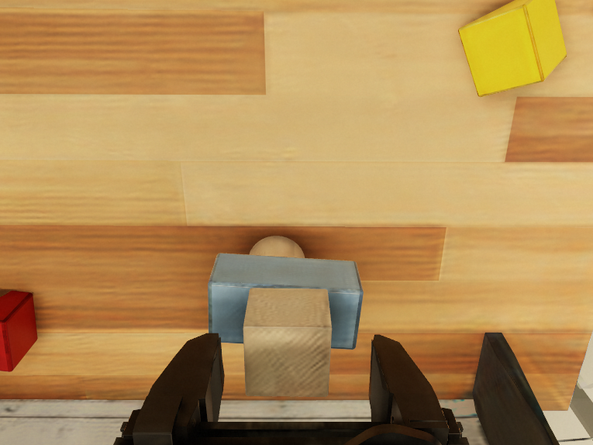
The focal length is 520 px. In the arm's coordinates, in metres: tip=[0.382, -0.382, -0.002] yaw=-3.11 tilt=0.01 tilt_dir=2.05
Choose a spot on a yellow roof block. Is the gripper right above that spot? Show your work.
Yellow roof block: pixel (533, 31)
Going straight down, the gripper lands at: (294, 326)
Error right in the image ≈ 0.088 m
Error up in the image ≈ 0.104 m
Image right, in the arm's axes = (cos(yaw), sin(yaw)) = (cos(-3.11), sin(-3.11)) = (-1.000, -0.032)
Image up, in the arm's axes = (-sin(yaw), cos(yaw)) = (0.032, -1.000)
Move = error right × image right + error up × image up = 0.088 × (-1.000, -0.032) + 0.104 × (0.032, -1.000) = (-0.085, -0.107) m
Target = tip + move = (0.382, -0.382) + (-0.085, -0.107) = (0.297, -0.489) m
Length of the move = √((-0.085)² + (-0.107)²) = 0.137 m
Lined up (within 0.02 m)? 0.137 ≥ 0.02, so no
